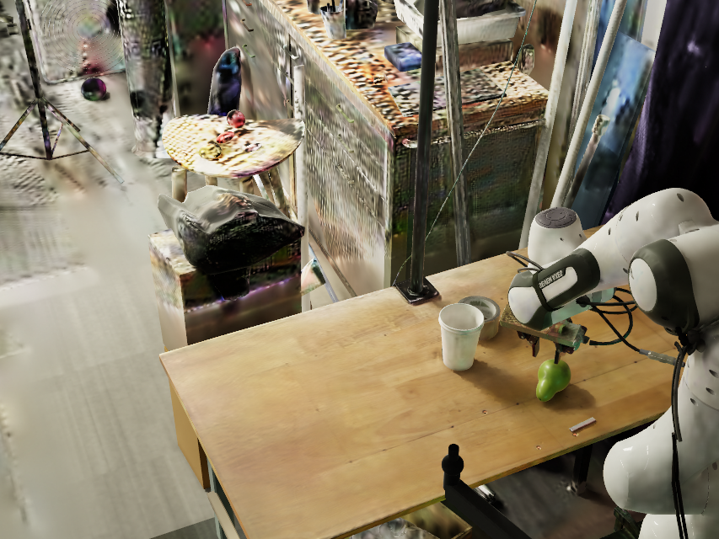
How far is the green avocado at (553, 376) from where the picture was taken?
Answer: 1.98m.
Tell me whether the spot at (29, 473) is closer to the camera than the white cup at (465, 336). Return a boolean.
Answer: False
Camera distance of the spot at (82, 429)?
Answer: 3.14m.
Measure how far the green avocado at (553, 376) and the white cup at (465, 336) are from each other.
Answer: 0.19m.
what depth is the spot at (108, 450) at
Answer: 3.06m.
Tell me the distance between the camera and the spot at (208, 478).
Answer: 2.92m.
How far do you reckon the spot at (82, 429) is from the spot at (422, 349)?
Answer: 1.46m.
